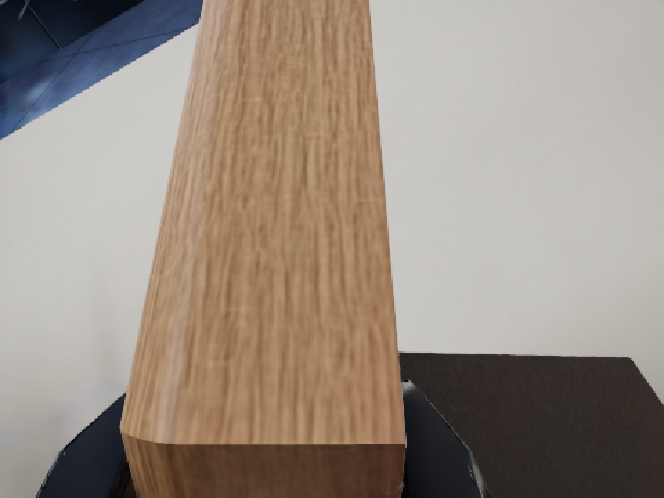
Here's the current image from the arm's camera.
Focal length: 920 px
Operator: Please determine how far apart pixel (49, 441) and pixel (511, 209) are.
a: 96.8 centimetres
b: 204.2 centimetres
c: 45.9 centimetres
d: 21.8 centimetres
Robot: d
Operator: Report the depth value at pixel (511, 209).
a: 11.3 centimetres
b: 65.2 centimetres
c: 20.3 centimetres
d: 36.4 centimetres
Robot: d
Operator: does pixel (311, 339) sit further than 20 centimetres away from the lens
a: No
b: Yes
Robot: a
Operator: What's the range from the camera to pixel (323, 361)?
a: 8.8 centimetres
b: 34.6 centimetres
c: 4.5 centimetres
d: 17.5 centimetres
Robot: a
